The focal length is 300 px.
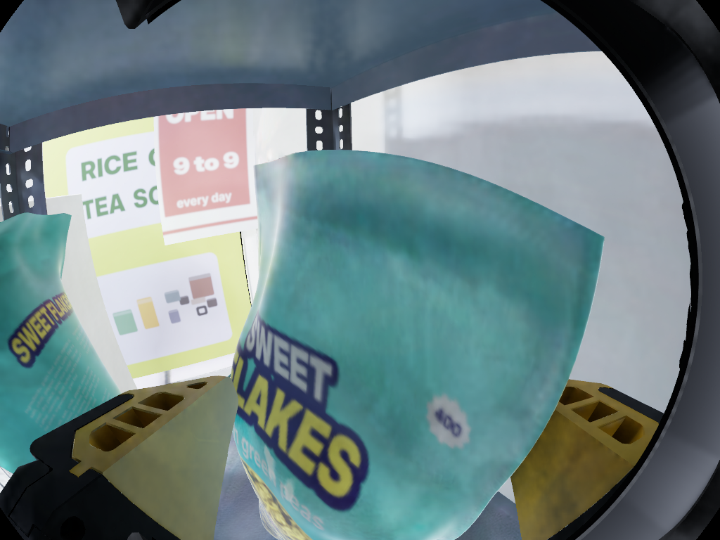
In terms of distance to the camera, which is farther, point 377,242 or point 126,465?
point 377,242

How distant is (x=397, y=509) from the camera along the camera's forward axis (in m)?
0.07

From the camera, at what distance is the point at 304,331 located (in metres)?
0.10

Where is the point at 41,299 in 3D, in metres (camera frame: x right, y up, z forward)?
(-0.174, -0.016, 0.095)

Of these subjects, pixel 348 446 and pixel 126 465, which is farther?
pixel 348 446

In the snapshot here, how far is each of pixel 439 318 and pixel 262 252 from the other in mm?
133

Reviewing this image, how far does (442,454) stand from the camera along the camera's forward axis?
0.217 feet

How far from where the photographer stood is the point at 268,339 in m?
0.12

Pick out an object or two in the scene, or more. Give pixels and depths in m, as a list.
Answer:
- teal snack bag (359, 384): 0.089 m

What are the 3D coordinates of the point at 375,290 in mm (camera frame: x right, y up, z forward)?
(4, -6, 82)

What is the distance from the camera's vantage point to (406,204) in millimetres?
69

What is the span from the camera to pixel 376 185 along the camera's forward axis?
2.95 inches

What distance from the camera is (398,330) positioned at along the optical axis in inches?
3.07

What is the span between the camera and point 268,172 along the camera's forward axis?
156 millimetres

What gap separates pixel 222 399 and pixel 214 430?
11 mm

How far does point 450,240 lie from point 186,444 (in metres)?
0.08

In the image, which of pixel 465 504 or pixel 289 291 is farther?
pixel 289 291

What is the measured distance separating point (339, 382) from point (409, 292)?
0.04m
